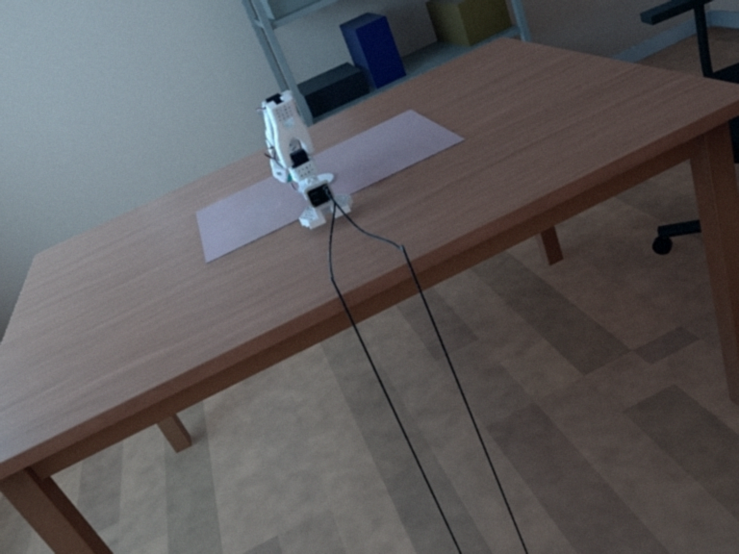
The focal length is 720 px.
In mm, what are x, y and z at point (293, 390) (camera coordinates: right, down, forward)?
(-250, 370, 2352)

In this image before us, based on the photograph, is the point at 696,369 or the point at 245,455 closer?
the point at 696,369

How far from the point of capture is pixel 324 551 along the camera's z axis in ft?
5.678

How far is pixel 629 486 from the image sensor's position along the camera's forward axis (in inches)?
61.85

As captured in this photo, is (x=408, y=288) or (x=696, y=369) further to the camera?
(x=696, y=369)

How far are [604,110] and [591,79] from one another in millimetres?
201

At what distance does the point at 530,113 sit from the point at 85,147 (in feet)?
7.420

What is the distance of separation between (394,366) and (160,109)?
169.7 cm

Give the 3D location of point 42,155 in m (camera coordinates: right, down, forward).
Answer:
(-1.412, -0.526, 3.106)

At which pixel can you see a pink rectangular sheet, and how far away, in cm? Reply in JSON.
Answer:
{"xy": [356, 167], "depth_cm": 165.2}

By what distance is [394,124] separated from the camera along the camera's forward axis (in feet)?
5.958

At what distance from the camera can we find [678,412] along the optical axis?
1.693 metres

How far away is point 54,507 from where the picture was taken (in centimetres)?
122.6

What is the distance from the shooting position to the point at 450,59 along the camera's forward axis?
3.007m

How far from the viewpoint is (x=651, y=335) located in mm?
1947

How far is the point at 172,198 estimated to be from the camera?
199.2cm

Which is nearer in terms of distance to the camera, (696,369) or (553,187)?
(553,187)

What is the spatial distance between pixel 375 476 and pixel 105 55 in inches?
85.31
